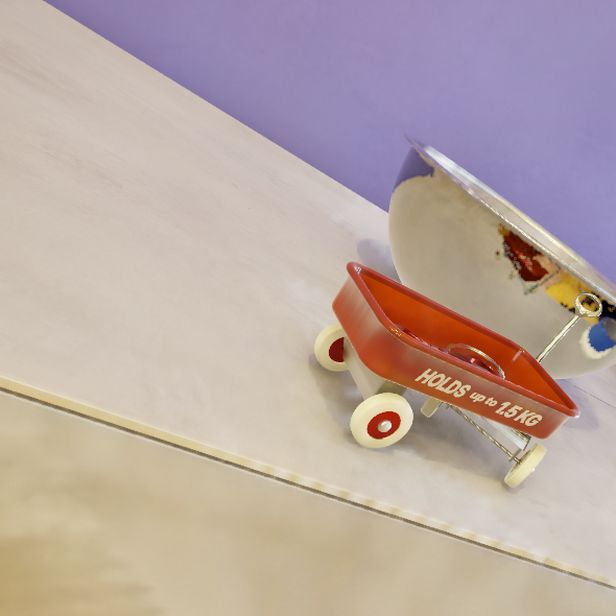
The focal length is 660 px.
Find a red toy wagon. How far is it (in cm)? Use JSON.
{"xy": [383, 373], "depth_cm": 20.2}
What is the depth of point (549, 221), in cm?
69.0
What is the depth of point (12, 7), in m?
0.398
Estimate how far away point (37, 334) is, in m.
0.163
